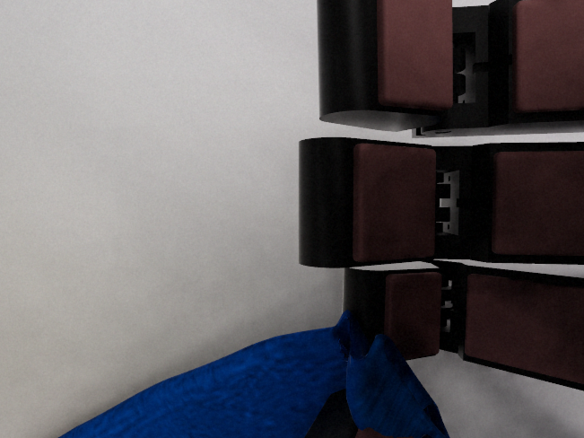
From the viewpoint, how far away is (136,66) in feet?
0.557

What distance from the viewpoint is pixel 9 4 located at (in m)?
0.167

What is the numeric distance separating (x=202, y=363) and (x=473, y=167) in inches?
4.96

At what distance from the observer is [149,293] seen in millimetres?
163

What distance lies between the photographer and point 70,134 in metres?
0.165

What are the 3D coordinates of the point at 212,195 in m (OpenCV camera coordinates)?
(-0.034, -0.010, 0.168)

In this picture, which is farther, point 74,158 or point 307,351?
point 74,158

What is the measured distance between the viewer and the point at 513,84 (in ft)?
0.287

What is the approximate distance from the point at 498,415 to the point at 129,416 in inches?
5.80

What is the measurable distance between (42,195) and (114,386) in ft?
0.270

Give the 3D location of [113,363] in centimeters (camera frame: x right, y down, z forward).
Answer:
(-7.1, 5.8, 16.0)

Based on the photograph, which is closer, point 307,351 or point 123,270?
point 307,351

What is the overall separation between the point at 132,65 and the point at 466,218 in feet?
0.483

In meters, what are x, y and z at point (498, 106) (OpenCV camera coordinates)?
(0.047, -0.026, 0.091)

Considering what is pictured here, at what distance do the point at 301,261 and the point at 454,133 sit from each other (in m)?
0.053

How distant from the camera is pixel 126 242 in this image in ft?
0.538

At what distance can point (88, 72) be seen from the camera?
0.168m

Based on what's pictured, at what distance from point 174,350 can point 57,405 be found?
49 mm

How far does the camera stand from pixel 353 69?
7.5cm

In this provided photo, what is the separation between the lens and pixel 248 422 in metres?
0.120
